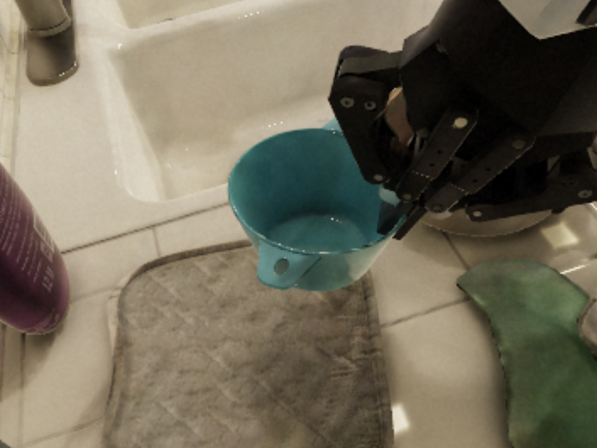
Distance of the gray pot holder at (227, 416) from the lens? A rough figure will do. Around 0.34 m.
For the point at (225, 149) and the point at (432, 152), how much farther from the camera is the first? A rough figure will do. Around 0.63 m.
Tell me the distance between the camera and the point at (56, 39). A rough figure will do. Around 0.73 m.
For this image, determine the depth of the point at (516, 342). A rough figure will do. Around 0.33 m.
